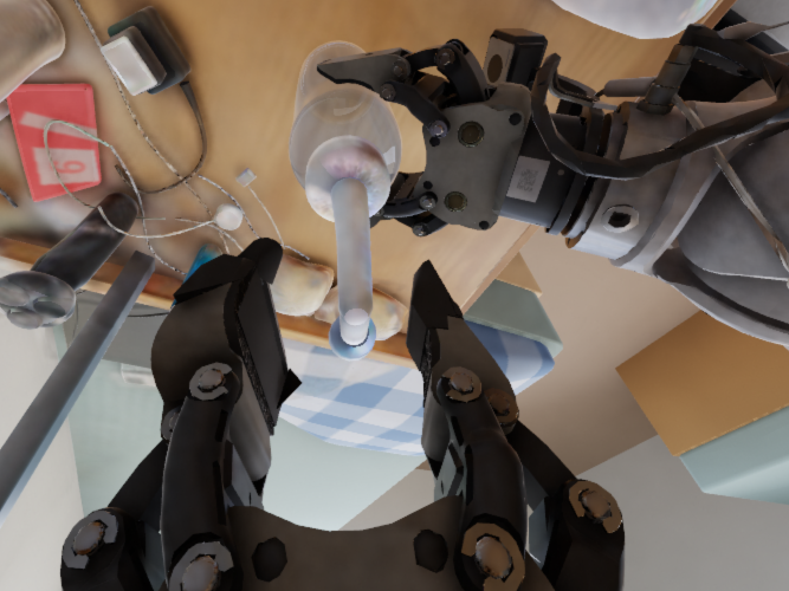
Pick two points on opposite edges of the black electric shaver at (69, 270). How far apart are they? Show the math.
Physical size: about 13.3 cm
Endpoints: (8, 318), (136, 219)
Size in the image = sqrt((136 - 8)^2 + (318 - 219)^2) = 162 px
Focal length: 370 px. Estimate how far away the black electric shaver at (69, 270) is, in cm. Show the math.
Depth = focal length * physical size / size in the image = 370 * 13.3 / 162 = 30.4 cm
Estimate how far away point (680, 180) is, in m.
0.151
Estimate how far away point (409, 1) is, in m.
0.283
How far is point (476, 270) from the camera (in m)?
0.467
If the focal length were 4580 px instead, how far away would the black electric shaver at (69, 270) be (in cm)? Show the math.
Depth = focal length * physical size / size in the image = 4580 * 13.3 / 162 = 376.0 cm
